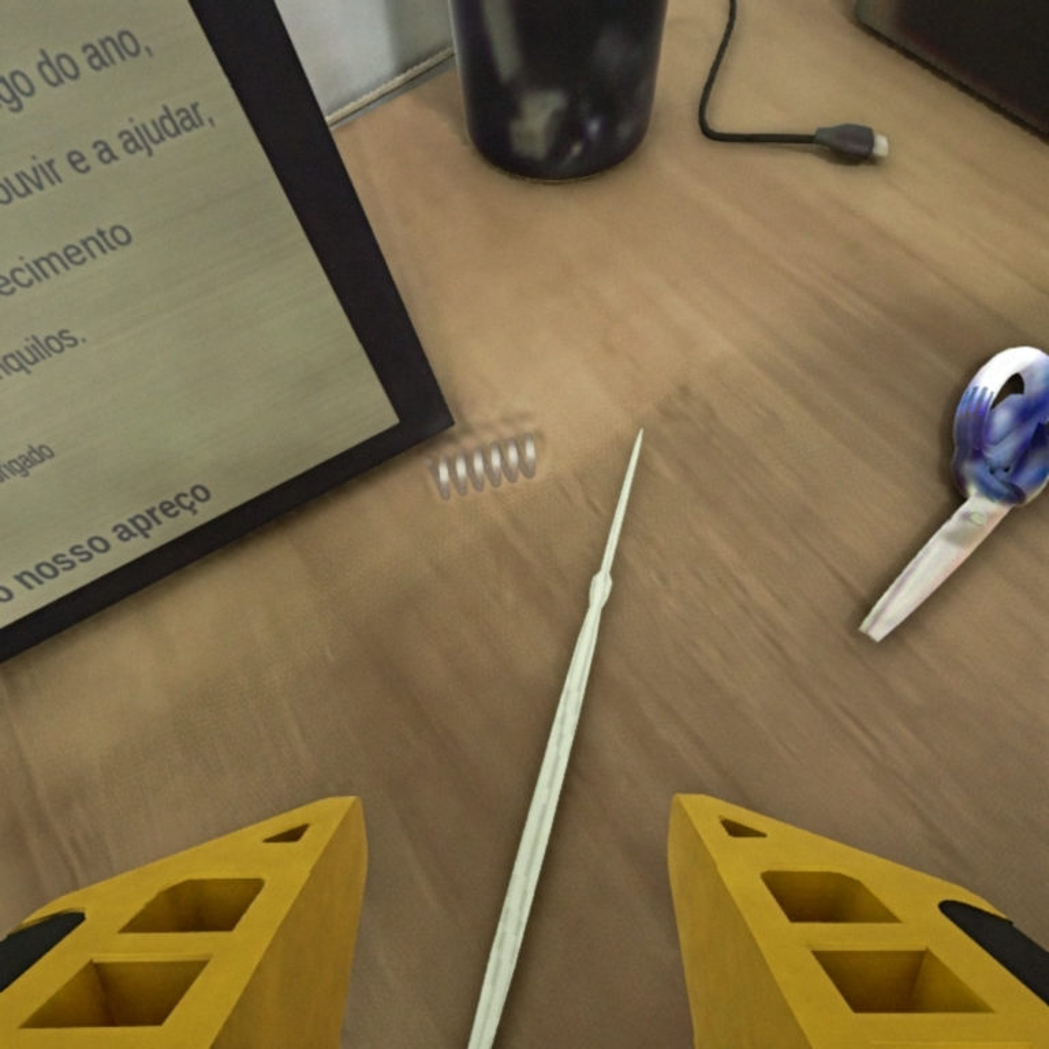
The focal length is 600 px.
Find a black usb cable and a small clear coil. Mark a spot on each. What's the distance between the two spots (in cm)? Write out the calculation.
Black usb cable: pixel (866, 140), depth: about 24.1 cm
Small clear coil: pixel (515, 458), depth: about 18.6 cm
Gap across the image: about 19.5 cm
Depth gap = 24.1 - 18.6 = 5.5 cm
Straight-line distance = sqrt(gap across the image^2 + depth gap^2) = sqrt(19.5^2 + 5.5^2) = 20.3 cm
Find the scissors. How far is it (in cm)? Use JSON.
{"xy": [1026, 443], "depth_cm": 18.5}
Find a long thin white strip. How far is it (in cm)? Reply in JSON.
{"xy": [523, 892], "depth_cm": 14.9}
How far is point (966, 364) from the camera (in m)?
0.208
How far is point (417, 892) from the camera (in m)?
0.153
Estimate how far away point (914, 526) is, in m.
0.185
